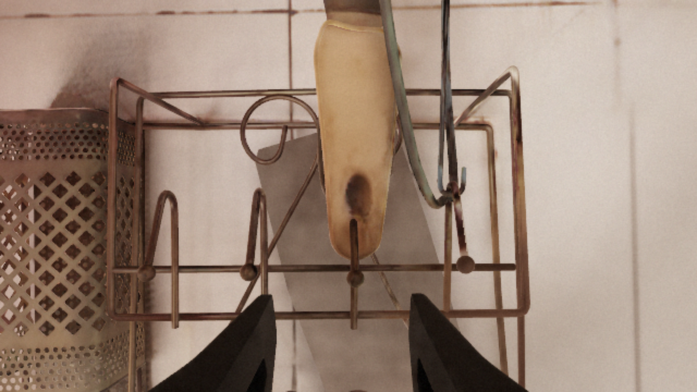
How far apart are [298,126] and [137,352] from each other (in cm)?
16.0

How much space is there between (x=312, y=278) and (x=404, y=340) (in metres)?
0.064

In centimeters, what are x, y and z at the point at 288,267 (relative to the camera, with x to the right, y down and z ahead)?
(-2.4, 2.8, 19.0)

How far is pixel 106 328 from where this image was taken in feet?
0.787

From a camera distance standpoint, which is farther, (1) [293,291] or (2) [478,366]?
(1) [293,291]

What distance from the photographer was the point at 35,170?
0.766ft

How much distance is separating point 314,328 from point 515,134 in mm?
157

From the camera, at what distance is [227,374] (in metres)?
0.076

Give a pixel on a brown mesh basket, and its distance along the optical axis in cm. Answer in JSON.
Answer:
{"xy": [24, 168], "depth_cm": 23.3}

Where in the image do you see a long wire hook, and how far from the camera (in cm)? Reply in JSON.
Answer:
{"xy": [447, 193], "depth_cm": 17.9}

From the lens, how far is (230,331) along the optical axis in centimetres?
9.1

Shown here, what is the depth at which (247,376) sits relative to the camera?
88 millimetres

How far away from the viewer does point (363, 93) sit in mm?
159

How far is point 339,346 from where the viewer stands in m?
0.275

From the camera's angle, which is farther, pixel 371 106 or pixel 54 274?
pixel 54 274

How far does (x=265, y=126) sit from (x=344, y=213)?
0.138m

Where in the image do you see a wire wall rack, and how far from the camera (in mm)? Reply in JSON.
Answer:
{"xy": [354, 267], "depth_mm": 163}

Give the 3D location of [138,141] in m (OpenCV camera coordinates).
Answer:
(-0.103, -0.027, 0.235)

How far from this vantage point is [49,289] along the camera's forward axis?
23.1cm
